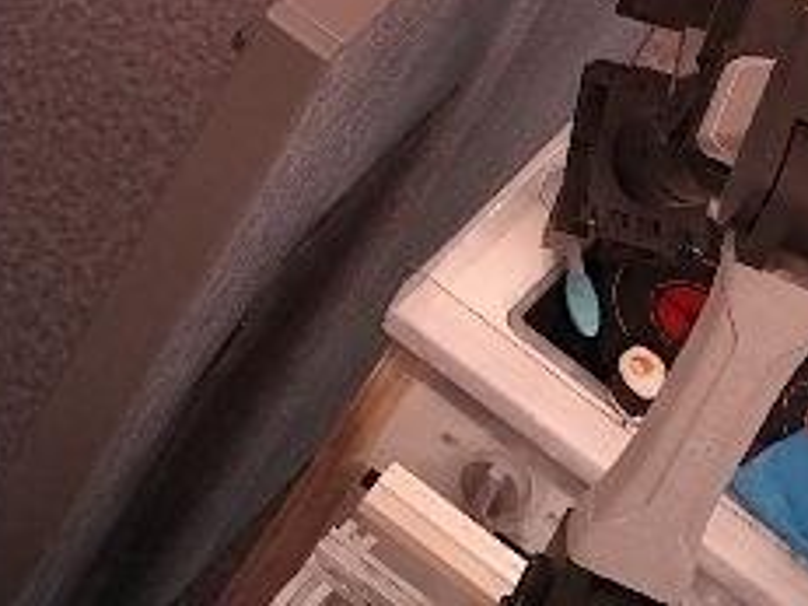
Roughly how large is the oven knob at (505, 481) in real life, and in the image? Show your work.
Actual size ≈ 4.2 cm
Opposite edges: (461, 487), (531, 479)
Size in pixels = √((531 − 461)² + (487 − 479)²) = 70 px
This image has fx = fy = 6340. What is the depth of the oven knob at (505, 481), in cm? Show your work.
Depth = focal length × actual size / size in pixels = 6340 × 4.2 / 70 = 380.4 cm
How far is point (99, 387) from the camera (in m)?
3.519
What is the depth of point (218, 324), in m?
3.628
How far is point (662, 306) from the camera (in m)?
3.686
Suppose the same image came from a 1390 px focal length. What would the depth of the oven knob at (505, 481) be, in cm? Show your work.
Depth = focal length × actual size / size in pixels = 1390 × 4.2 / 70 = 83.4 cm
